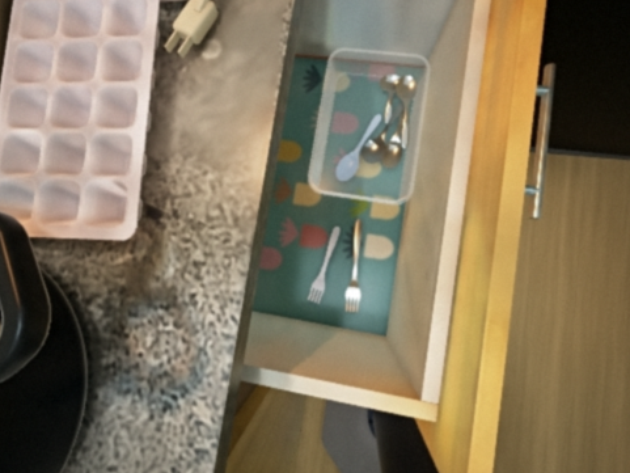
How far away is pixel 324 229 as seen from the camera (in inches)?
22.18

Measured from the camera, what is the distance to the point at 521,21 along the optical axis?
243 millimetres

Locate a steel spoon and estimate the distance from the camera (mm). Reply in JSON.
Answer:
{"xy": [393, 157], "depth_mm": 549}

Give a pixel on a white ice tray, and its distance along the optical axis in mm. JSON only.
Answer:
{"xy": [45, 163], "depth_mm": 215}

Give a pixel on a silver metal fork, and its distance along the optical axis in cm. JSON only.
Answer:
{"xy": [354, 291], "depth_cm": 54.6}

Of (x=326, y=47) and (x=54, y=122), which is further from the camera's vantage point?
(x=326, y=47)

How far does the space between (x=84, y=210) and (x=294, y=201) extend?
15.37 inches

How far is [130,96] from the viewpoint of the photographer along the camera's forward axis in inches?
8.63

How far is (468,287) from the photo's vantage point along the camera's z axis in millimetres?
269

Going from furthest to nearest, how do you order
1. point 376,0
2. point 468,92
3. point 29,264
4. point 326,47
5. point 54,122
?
1. point 326,47
2. point 376,0
3. point 468,92
4. point 54,122
5. point 29,264

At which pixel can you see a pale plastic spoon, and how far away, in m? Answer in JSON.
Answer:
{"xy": [351, 161], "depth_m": 0.559}

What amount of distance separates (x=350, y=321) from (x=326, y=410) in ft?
2.027

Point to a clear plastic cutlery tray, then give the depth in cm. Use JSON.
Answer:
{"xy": [338, 112], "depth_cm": 57.1}

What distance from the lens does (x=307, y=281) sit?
56.0 centimetres

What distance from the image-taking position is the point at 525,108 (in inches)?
9.35

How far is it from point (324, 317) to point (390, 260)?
0.167m

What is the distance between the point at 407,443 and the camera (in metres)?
0.685

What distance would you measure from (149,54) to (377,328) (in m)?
0.506

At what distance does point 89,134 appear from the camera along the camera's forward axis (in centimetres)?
21.1

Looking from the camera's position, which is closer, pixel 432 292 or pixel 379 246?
pixel 432 292

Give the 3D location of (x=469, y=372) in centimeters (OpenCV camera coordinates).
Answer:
(13.3, 11.6, 24.3)

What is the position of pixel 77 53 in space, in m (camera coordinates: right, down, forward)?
(-0.182, -0.142, 0.227)
